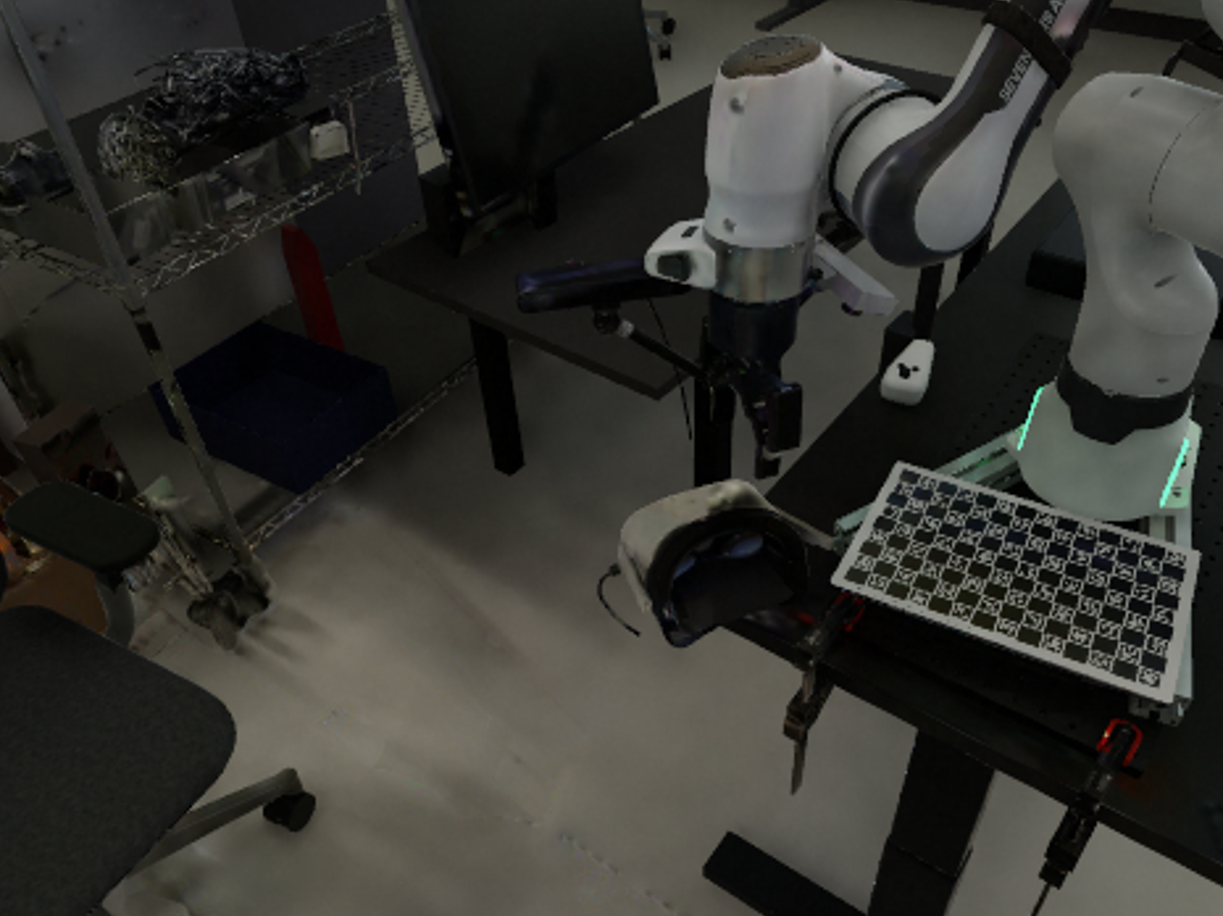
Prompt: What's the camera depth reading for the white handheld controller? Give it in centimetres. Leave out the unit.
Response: 119.9

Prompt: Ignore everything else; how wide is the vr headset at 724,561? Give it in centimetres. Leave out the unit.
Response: 13.5

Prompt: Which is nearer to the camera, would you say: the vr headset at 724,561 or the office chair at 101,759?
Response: vr headset

